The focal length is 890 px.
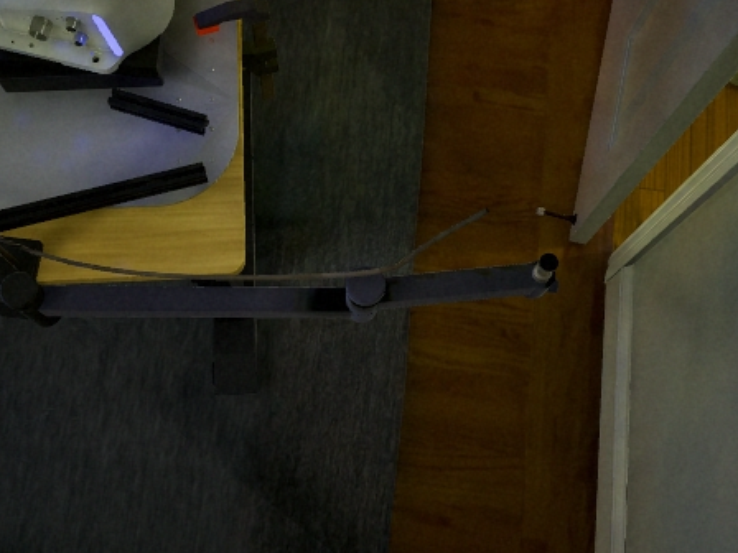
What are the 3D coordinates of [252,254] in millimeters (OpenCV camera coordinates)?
(-226, -43, 1711)

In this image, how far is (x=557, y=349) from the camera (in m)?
1.776

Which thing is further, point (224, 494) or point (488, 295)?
point (224, 494)

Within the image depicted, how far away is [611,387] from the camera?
66.47 inches

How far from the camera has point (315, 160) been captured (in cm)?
185.9

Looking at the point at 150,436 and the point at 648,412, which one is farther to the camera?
the point at 150,436

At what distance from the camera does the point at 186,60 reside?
3.547ft

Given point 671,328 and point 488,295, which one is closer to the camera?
point 488,295

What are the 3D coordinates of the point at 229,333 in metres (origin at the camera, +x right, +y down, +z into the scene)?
(-0.264, 0.108, 1.665)

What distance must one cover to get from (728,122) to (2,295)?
1.682 metres

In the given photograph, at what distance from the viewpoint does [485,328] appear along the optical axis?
1781 mm

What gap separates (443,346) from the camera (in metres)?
1.767

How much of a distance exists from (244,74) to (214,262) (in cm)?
91.7

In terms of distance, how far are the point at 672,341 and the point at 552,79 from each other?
738 millimetres

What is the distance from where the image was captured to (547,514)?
1.687 m

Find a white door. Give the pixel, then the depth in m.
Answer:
(681, 73), 1.278 m

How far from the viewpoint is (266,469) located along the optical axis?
66.10 inches

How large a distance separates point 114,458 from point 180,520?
0.175 m
